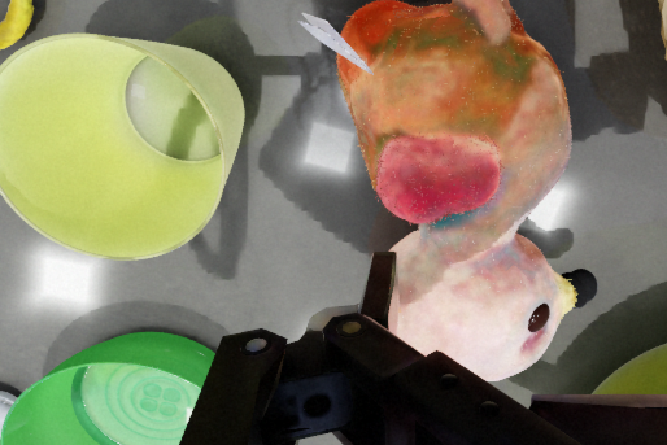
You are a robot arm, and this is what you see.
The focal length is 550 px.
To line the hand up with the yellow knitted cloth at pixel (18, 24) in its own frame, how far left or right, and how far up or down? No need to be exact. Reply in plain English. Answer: To center the yellow knitted cloth at pixel (18, 24) on the tool axis, the gripper moves 20 centimeters to the left and 6 centimeters up.
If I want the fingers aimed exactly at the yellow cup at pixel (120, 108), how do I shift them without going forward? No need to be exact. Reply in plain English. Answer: Roughly 17 centimeters to the left and 3 centimeters up.
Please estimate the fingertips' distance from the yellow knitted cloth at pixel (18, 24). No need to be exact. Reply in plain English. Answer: 23 centimeters, roughly.
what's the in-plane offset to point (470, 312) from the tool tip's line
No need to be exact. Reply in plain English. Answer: Needs 2 centimeters to the left and 5 centimeters down to point at point (470, 312).
